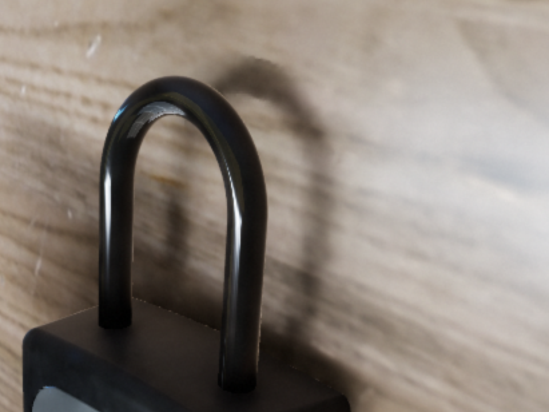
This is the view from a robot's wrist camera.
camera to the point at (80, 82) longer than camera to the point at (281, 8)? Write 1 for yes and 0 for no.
1
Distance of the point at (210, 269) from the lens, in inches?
Approximately 9.5 inches.
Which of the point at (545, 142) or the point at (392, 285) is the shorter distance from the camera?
The point at (545, 142) is closer.
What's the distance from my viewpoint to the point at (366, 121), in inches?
7.8 inches from the camera.
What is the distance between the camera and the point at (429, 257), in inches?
Approximately 7.5 inches.
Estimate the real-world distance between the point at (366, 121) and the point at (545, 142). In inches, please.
My estimate is 1.6 inches.
